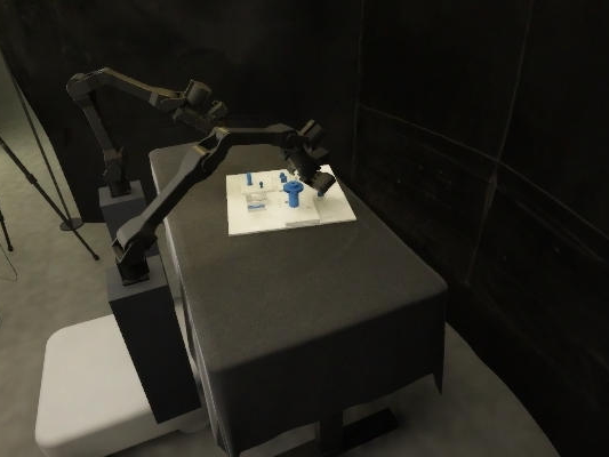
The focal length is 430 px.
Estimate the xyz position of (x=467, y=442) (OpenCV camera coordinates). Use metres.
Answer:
(0.567, 0.744, 1.476)

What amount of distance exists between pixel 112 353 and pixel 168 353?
496 mm

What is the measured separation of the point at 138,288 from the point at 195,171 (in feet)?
1.075

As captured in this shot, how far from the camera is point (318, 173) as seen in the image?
1.317 meters

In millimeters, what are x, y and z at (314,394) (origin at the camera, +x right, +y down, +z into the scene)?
(25, 399, 1028)

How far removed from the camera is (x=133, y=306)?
3.570ft

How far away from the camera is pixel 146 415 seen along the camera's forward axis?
139.5cm

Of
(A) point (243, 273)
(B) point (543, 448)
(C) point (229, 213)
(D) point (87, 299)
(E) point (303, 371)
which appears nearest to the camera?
(E) point (303, 371)

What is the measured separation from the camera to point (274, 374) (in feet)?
3.081

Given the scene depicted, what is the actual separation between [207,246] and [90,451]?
0.794 meters

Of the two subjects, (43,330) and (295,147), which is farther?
(43,330)

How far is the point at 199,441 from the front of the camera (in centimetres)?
152.3

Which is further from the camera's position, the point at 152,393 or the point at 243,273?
the point at 152,393

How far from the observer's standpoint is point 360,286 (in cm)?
106.1

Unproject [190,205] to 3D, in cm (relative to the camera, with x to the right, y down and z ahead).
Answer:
(-37.5, -7.7, 142.0)

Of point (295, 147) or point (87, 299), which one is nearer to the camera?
point (295, 147)

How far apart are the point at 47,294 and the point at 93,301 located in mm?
263

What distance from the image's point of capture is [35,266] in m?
2.396

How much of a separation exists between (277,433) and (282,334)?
290 mm

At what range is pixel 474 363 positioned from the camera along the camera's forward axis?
1.745 meters

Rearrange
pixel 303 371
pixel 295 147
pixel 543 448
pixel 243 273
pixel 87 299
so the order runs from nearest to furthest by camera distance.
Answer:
pixel 303 371 < pixel 243 273 < pixel 295 147 < pixel 543 448 < pixel 87 299

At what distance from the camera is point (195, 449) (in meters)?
1.500

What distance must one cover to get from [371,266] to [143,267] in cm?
58.8
